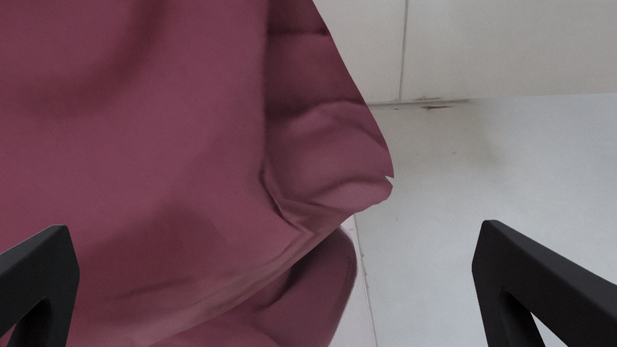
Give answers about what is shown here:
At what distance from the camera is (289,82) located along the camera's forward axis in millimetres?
211

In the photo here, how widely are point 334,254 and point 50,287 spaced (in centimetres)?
27.6

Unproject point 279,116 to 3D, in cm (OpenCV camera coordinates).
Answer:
(-1.1, -2.1, 20.8)

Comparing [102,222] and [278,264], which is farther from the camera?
[278,264]

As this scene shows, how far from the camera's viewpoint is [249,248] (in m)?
0.24

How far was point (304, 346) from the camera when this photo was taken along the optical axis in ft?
1.15

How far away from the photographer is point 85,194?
20.7 cm

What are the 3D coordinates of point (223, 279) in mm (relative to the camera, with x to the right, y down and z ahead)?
(-39, 48, 255)

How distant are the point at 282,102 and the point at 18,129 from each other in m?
0.09

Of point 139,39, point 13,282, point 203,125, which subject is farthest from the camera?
point 203,125

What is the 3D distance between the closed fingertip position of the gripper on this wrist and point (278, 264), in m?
0.16

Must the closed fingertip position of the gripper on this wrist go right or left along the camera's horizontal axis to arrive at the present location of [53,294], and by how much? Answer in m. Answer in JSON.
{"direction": "left", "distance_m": 0.042}

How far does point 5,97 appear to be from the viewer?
18.1 cm

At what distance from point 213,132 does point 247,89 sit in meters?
0.02

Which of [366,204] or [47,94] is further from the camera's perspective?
[366,204]

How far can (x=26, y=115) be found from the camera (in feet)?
0.61

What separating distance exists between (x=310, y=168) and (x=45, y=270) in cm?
13.4

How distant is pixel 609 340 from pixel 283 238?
0.17 meters

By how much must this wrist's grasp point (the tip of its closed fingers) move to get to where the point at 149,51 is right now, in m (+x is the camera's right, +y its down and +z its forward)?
(-0.044, -0.054, 0.060)

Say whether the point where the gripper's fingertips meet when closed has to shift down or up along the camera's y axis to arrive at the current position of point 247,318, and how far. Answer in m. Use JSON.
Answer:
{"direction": "down", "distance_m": 0.068}

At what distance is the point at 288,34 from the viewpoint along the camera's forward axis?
0.21m

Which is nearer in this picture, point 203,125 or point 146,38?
point 146,38

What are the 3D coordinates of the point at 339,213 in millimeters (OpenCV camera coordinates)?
(15, 19, 262)

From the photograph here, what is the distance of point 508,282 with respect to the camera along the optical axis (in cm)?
10.3

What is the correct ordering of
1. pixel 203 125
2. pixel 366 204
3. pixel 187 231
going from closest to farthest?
pixel 203 125
pixel 187 231
pixel 366 204

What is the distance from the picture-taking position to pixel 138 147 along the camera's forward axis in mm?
196

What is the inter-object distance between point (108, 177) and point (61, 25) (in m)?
0.06
